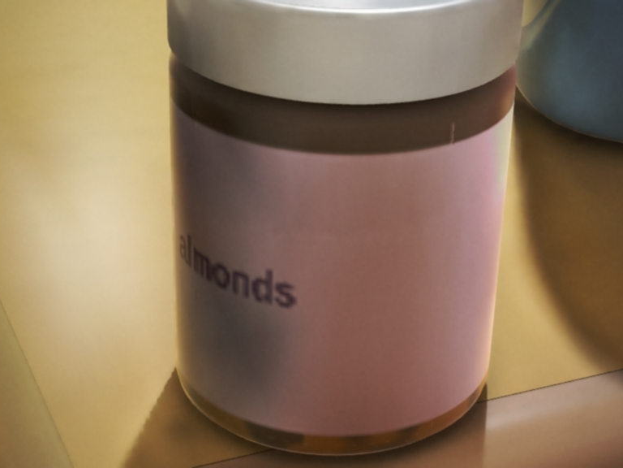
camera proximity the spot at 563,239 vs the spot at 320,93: The spot at 320,93.
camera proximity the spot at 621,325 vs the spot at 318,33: The spot at 318,33.
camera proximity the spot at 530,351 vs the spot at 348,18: The spot at 348,18.
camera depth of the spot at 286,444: 35 centimeters.
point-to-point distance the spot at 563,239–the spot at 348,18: 19 centimeters.
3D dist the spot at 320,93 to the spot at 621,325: 15 centimeters.
